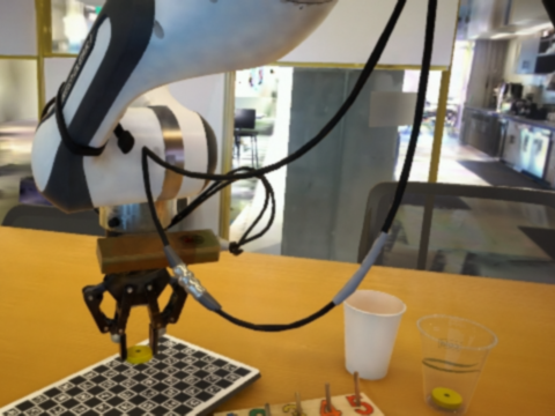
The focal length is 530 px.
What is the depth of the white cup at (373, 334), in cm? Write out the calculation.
True size ≈ 7.1 cm
Endpoints: (344, 326), (394, 341)
Apparent size = √((394 - 344)² + (341 - 326)²) = 52 px
Depth = focal length · true size / apparent size = 530 · 7.1 / 52 = 72.4 cm
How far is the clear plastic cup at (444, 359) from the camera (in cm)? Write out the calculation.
True size ≈ 12.3 cm
Endpoints: (425, 401), (463, 318)
Apparent size = √((463 - 425)² + (401 - 318)²) = 91 px
Depth = focal length · true size / apparent size = 530 · 12.3 / 91 = 71.6 cm
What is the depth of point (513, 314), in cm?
99.9
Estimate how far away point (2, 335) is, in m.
0.867
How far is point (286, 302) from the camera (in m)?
1.026
